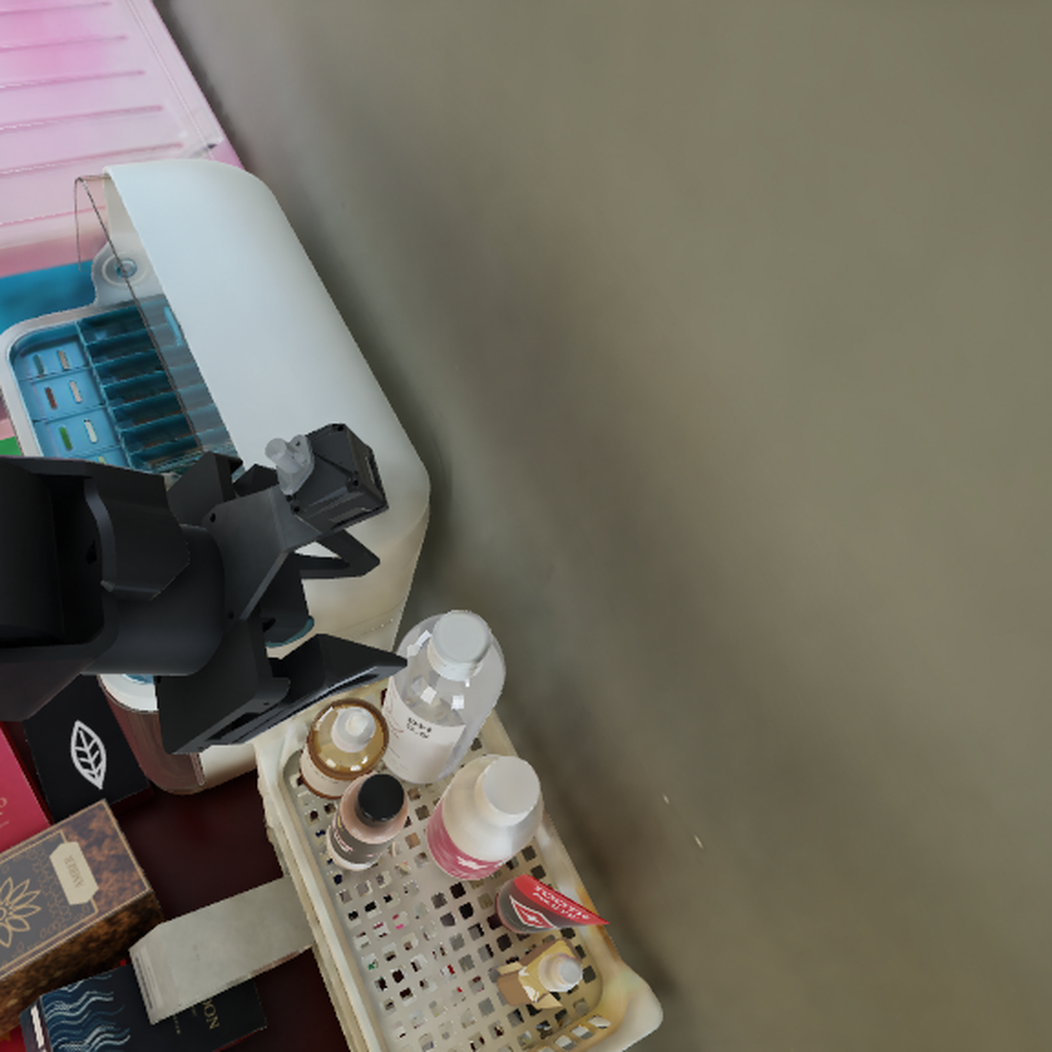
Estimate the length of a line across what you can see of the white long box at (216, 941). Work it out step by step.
Real size: about 7.0 cm
Opposite edges: (201, 907), (237, 984)
Apparent size = sqrt((237 - 201)^2 + (984 - 907)^2) = 85 px
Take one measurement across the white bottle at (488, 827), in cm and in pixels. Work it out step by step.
Real size: about 5.5 cm
Opposite edges: (447, 786), (515, 854)
Apparent size = sqrt((515 - 447)^2 + (854 - 786)^2) = 96 px
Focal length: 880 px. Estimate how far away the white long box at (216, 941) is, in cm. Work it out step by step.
Depth = focal length * real size / apparent size = 880 * 7.0 / 85 = 72.5 cm
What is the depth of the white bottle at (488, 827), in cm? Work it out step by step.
Depth = focal length * real size / apparent size = 880 * 5.5 / 96 = 50.4 cm
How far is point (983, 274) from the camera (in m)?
0.24
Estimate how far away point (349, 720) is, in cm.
50.7
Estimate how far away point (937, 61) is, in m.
0.23
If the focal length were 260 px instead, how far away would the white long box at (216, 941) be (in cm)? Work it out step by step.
Depth = focal length * real size / apparent size = 260 * 7.0 / 85 = 21.4 cm
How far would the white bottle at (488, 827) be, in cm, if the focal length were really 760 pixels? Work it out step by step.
Depth = focal length * real size / apparent size = 760 * 5.5 / 96 = 43.5 cm
